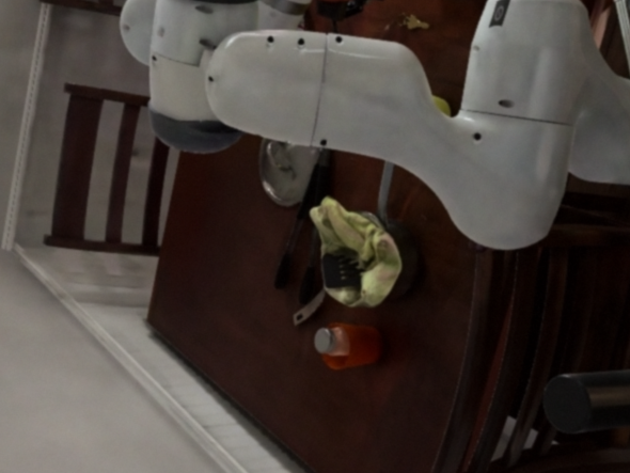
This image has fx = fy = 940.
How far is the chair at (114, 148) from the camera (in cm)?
235.9
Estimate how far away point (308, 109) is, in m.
0.86
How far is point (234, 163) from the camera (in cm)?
200.3
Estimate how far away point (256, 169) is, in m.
1.93
